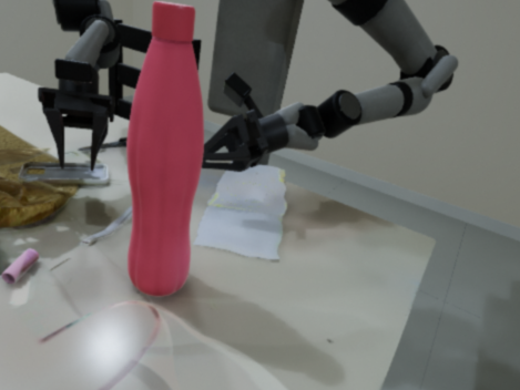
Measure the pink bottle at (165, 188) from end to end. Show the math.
Real size ≈ 26.3 cm
Endpoints: (165, 38), (165, 295)
Size in pixels = 295 - 38 = 257 px
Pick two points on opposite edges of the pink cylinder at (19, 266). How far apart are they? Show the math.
Real size ≈ 4.9 cm
Endpoints: (5, 281), (35, 251)
Size in pixels = √((35 - 5)² + (281 - 251)²) = 42 px
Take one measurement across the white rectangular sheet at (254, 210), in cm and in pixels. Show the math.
Real size ≈ 13.4 cm
Endpoints: (208, 204), (283, 214)
Size in pixels = √((283 - 208)² + (214 - 204)²) = 76 px
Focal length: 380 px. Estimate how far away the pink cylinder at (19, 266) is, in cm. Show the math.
Distance = focal length × real size / size in pixels = 380 × 4.9 / 42 = 44.3 cm
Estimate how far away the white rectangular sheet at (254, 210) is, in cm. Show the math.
Distance = focal length × real size / size in pixels = 380 × 13.4 / 76 = 67.0 cm
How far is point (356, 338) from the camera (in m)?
0.440
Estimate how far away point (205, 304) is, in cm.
45.5
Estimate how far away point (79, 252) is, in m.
0.507
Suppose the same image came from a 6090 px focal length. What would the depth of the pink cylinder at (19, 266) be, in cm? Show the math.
Distance = focal length × real size / size in pixels = 6090 × 4.9 / 42 = 710.5 cm
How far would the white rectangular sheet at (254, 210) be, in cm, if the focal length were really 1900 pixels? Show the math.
Distance = focal length × real size / size in pixels = 1900 × 13.4 / 76 = 335.0 cm
